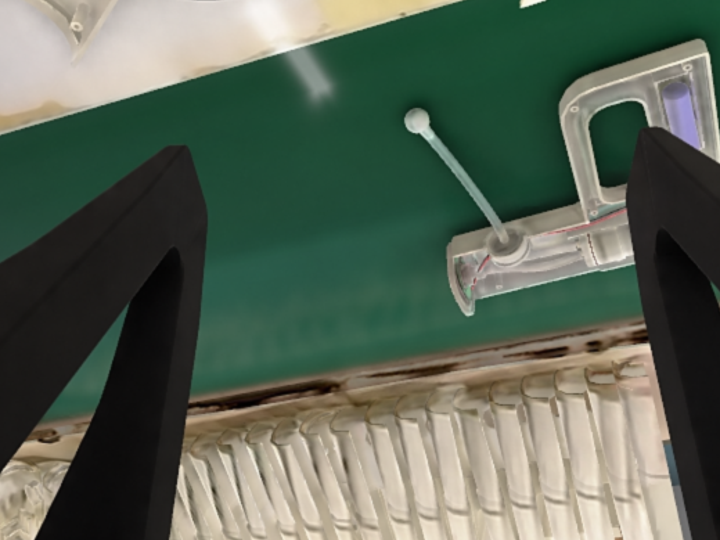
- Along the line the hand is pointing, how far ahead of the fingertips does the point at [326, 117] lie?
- approximately 28.9 cm
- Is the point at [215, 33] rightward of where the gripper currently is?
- no
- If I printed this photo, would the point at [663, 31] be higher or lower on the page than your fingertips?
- higher
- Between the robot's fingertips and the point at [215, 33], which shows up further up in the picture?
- the point at [215, 33]
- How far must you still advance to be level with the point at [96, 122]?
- approximately 28.7 cm
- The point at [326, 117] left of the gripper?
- yes
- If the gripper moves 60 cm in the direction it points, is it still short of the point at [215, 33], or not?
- no
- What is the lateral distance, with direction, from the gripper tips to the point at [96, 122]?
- 18.2 cm left
